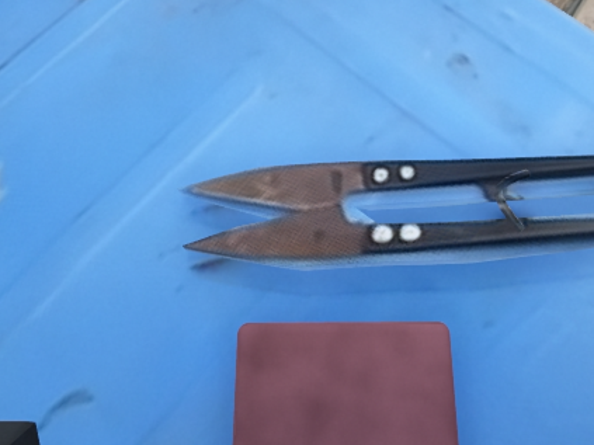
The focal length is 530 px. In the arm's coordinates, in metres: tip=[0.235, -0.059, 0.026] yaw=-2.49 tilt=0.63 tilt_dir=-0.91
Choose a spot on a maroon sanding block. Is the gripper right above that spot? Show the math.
Maroon sanding block: at (311, 388)
Spot straight below the gripper: (326, 383)
Offset right in the picture ≈ -0.003 m
Offset up in the picture ≈ -0.001 m
Picture right, in the arm's axes = (cos(yaw), sin(yaw)) = (cos(-2.49), sin(-2.49)) = (-0.795, -0.606)
Picture up, in the arm's axes = (-sin(yaw), cos(yaw)) = (0.606, -0.795)
Move = offset right × picture right + offset up × picture up = -0.003 × (-0.795, -0.606) + (-0.001) × (0.606, -0.795) = (0.002, 0.003) m
Goal = tip + move = (0.235, -0.059) + (0.002, 0.003) = (0.237, -0.056) m
Distance to move = √(0.002² + 0.003²) = 0.004 m
Lined up (within 0.02 m)? 0.004 < 0.02, so yes
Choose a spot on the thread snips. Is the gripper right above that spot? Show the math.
Thread snips: at (327, 225)
Spot straight below the gripper: (326, 383)
Offset right in the picture ≈ 0.001 m
Offset up in the picture ≈ 0.041 m
Picture right, in the arm's axes = (cos(yaw), sin(yaw)) = (cos(-2.49), sin(-2.49)) = (-0.795, -0.606)
Picture up, in the arm's axes = (-sin(yaw), cos(yaw)) = (0.606, -0.795)
Move = offset right × picture right + offset up × picture up = 0.001 × (-0.795, -0.606) + 0.041 × (0.606, -0.795) = (0.024, -0.033) m
Goal = tip + move = (0.235, -0.059) + (0.024, -0.033) = (0.259, -0.092) m
Distance to move = √(0.024² + (-0.033)²) = 0.041 m
Lined up (within 0.02 m)? 0.041 ≥ 0.02, so no
